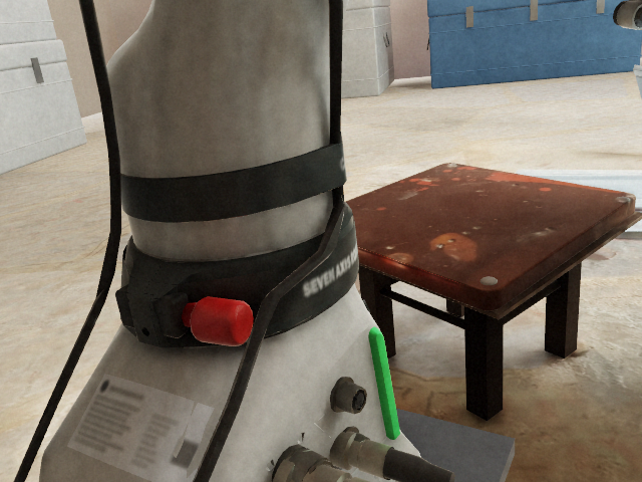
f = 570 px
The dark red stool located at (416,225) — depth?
65.1 centimetres.
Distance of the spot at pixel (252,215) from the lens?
24.8 centimetres.
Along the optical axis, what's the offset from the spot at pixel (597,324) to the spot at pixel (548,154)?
84.4 centimetres.
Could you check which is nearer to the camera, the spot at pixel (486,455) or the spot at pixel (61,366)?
The spot at pixel (486,455).
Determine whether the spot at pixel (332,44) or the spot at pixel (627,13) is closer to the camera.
The spot at pixel (332,44).
